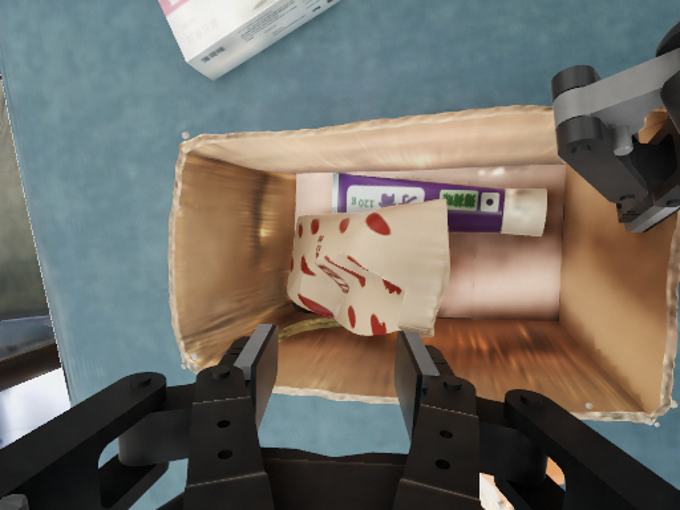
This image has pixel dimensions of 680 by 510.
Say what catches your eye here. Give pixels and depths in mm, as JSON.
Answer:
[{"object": "beige crumpled wrapper", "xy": [371, 296], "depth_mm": 255}]

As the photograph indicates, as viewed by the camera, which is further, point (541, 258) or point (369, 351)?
point (541, 258)

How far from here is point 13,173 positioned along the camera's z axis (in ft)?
4.447

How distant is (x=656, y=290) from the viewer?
178mm

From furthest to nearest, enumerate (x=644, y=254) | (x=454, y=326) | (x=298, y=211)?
(x=298, y=211), (x=454, y=326), (x=644, y=254)

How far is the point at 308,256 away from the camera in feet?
0.939

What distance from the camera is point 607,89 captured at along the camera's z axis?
113 mm

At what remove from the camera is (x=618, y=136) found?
0.393 ft

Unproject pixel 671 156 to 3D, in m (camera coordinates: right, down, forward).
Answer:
(0.121, -0.036, 0.150)

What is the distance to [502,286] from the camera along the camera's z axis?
325 mm

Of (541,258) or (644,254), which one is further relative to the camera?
(541,258)

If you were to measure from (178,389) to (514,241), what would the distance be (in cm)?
28.1

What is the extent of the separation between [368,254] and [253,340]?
100mm

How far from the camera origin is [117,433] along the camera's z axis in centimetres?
8.8

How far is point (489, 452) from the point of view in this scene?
0.102 m

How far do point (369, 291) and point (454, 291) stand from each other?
10.7 cm

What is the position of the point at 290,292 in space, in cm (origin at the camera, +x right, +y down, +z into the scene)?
(-3.8, 2.9, 31.1)
